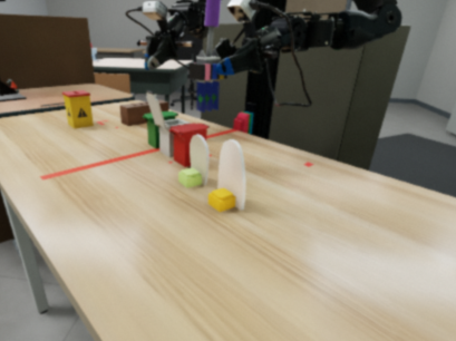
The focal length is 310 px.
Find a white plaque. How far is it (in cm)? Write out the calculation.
Pixel: (219, 200)
Endpoints: (226, 140), (226, 209)
Size in the image = 209 - 140 = 69 px
Physical size: about 10.8 cm
Depth = focal length * physical size / size in the image = 310 * 10.8 / 69 = 48.5 cm
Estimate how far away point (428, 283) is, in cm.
35.1
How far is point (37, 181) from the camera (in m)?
0.569
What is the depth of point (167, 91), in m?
1.905
